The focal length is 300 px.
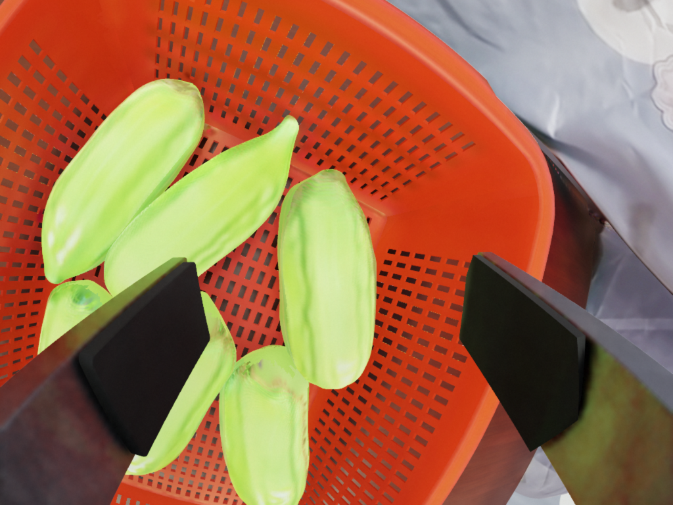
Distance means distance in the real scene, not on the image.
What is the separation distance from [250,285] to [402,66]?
0.14 meters

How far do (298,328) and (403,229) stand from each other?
0.09 metres

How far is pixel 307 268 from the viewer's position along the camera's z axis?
0.453 ft

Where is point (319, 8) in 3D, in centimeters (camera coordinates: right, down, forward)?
(-0.6, -8.6, 8.2)

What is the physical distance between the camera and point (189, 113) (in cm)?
11.8

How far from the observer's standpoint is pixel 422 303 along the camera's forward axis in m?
0.15

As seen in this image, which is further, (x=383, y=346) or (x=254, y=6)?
(x=383, y=346)

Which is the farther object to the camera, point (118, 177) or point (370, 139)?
point (370, 139)

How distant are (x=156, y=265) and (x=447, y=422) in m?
0.15

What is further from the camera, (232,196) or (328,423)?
(328,423)

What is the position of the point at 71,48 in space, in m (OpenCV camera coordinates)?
(-0.115, -0.089, 0.073)

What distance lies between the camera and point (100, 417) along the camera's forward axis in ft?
0.10

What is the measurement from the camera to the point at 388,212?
0.20 metres

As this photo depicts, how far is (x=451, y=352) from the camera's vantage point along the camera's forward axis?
0.433 feet

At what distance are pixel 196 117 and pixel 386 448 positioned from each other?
193mm

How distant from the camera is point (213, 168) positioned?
0.12 meters

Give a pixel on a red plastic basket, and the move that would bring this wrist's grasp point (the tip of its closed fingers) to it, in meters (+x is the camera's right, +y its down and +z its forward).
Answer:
(110, 43), offset (-0.110, -0.115, 0.020)

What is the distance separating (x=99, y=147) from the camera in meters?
0.10
